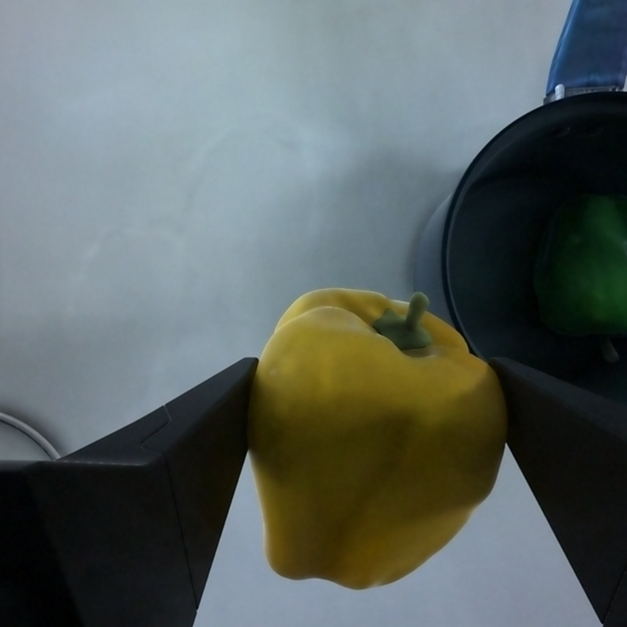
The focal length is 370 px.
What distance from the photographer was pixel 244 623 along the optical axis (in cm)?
27.4

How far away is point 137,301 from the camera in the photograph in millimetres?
275

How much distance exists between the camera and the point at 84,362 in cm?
27.5

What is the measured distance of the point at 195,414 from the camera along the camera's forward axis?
0.070 m

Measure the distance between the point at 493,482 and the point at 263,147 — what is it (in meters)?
0.258

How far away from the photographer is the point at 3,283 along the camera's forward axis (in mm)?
276

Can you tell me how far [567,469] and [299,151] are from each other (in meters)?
0.257

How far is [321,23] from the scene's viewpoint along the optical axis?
0.274 metres

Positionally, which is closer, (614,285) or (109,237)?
(614,285)

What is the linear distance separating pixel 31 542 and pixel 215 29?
33.5 cm

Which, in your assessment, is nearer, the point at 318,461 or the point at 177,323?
the point at 318,461

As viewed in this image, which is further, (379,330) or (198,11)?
(198,11)

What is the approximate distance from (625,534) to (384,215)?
0.781 ft

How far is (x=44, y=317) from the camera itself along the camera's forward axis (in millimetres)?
276

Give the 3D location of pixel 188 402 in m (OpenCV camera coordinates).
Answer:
(-0.025, 0.018, 0.076)

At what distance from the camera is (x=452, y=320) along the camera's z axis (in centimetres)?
18.7

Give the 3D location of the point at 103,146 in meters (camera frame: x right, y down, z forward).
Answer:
(-0.155, -0.124, 0.275)
